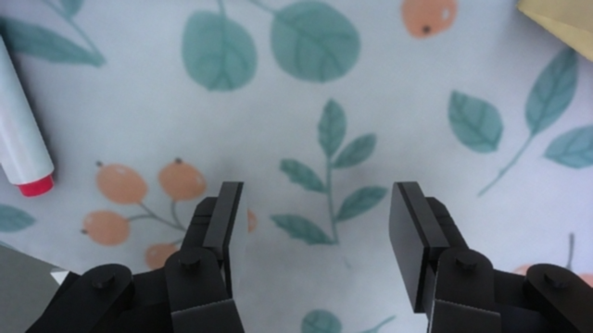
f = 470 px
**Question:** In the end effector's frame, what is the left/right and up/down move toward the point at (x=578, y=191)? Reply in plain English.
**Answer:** To line the gripper up with the point at (x=578, y=191) in its own frame, it should move 122 millimetres to the right and 26 millimetres down.

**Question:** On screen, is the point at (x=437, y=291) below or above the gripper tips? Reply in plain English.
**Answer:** In the image, the point at (x=437, y=291) is below the gripper tips.

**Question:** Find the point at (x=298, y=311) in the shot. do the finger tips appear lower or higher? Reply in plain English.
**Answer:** The finger tips are higher in the shot.

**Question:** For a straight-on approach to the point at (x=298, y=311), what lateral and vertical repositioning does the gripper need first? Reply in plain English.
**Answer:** Slide 6 millimetres to the left and 94 millimetres down.

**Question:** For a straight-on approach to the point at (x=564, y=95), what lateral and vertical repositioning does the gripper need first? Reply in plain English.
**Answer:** Slide 103 millimetres to the right and 20 millimetres up.

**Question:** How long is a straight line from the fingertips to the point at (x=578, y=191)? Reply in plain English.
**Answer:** Around 137 millimetres to the point at (x=578, y=191).

